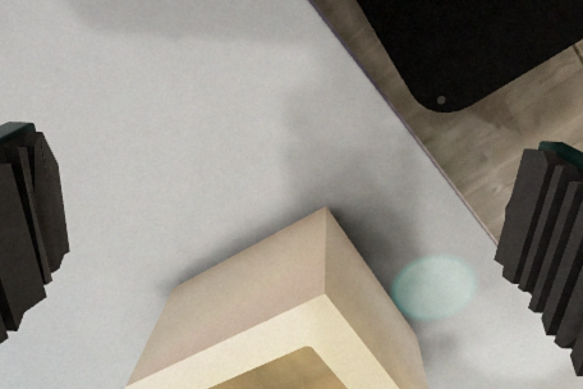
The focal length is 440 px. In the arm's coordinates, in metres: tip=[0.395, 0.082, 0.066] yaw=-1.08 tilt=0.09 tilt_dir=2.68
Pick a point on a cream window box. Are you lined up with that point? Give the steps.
Cream window box: at (292, 370)
Spot straight below the gripper: (316, 49)
Gap right in the picture ~ -0.002 m
Gap up in the picture ~ -0.139 m
Picture right, in the arm's axes = (cos(yaw), sin(yaw)) = (cos(-1.08), sin(-1.08)) = (0.471, -0.882)
Picture up, in the arm's axes = (-sin(yaw), cos(yaw)) = (0.882, 0.471)
Move = gap right * picture right + gap up * picture up = -0.002 * (0.471, -0.882) + (-0.139) * (0.882, 0.471) = (-0.124, -0.064) m
Target = tip + move = (0.395, 0.082) + (-0.124, -0.064) = (0.271, 0.018) m
Length of the move = sqrt((-0.124)**2 + (-0.064)**2) = 0.140 m
Lined up (within 0.02 m)? 0.140 >= 0.02, so no
